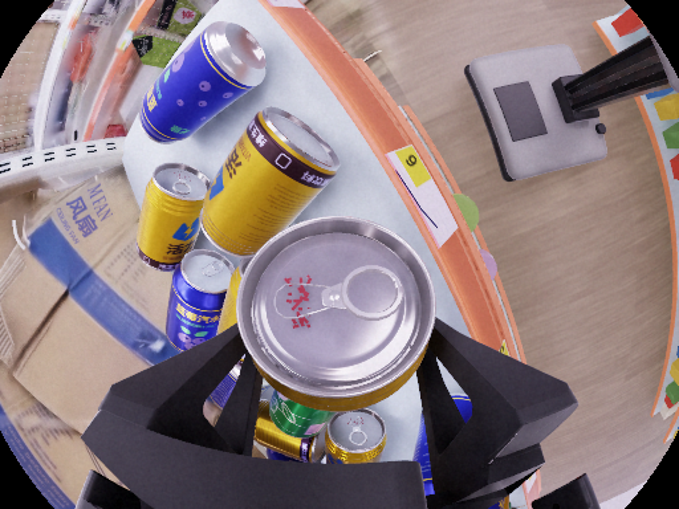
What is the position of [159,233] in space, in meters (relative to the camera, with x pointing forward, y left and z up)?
(0.195, 0.158, 0.018)

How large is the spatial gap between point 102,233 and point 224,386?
0.236 m

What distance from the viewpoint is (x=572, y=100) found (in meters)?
0.509

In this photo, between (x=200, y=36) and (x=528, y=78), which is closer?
(x=200, y=36)

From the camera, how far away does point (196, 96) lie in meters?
0.147

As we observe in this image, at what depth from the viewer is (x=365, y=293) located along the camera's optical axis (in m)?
0.078

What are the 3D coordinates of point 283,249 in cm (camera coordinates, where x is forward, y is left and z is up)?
(9.0, 2.0, 0.2)

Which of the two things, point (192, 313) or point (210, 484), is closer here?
point (210, 484)

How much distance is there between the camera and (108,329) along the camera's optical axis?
20.1 cm

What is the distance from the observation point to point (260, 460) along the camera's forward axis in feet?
0.107

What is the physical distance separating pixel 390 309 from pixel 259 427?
278 mm

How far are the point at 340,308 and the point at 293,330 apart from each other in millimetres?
15

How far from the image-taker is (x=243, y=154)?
0.136 meters

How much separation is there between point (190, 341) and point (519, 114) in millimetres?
1044

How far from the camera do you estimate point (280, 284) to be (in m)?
0.080

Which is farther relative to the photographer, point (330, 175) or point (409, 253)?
point (330, 175)

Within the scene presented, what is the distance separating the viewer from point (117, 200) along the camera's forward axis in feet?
0.859
